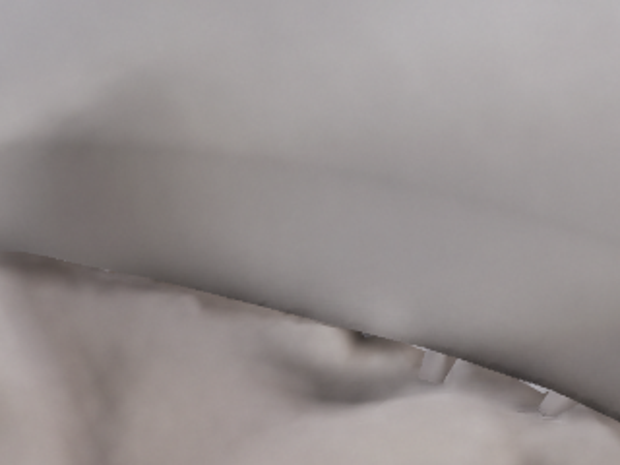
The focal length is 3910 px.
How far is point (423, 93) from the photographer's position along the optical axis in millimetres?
337

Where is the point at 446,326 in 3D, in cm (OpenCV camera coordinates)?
(1.2, 0.8, 34.5)

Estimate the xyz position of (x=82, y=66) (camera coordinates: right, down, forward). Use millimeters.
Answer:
(-20, -14, 342)

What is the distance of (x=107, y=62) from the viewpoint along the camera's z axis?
1.121ft

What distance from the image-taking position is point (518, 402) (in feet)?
1.121

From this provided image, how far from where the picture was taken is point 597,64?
0.330 metres

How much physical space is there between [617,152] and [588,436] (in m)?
0.025

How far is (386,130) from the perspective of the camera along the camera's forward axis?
0.341 m

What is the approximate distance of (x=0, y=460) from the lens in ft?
1.110

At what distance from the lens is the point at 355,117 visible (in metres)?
0.341

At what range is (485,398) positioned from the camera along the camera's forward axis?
341mm

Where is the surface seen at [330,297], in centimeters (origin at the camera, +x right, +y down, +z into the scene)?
(0.2, 0.6, 34.7)

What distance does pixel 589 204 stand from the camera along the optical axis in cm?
33.8
